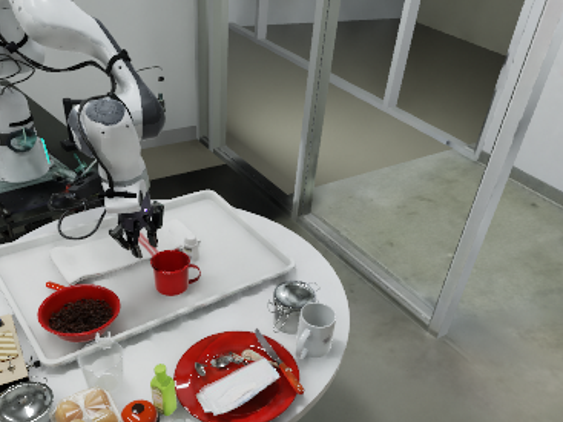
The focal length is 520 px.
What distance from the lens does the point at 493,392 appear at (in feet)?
6.56

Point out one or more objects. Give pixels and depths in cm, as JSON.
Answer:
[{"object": "red bowl", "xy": [111, 298], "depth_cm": 118.0}, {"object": "folded towel", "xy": [238, 392], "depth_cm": 99.2}, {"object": "clear measuring cup", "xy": [98, 370], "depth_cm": 105.5}, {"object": "red mug", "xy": [172, 266], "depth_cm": 131.4}]

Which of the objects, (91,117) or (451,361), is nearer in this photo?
(91,117)

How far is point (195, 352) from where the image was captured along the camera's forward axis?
3.613 ft

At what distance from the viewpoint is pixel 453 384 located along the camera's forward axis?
2.02 meters

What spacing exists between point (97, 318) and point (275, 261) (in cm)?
48.0

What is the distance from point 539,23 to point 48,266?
5.085 ft

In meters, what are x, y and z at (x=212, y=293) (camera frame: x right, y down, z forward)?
(-0.166, 0.213, 1.287)

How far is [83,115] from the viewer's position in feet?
3.34

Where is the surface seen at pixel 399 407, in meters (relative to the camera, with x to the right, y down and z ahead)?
(0.464, 0.768, 1.904)

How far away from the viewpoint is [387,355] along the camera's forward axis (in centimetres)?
213.3

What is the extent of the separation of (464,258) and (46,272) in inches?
58.26

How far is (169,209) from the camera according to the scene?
5.212ft

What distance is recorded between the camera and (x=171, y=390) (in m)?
0.95

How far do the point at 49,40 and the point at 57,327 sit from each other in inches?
22.60

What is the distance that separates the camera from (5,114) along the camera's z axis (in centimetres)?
147.7
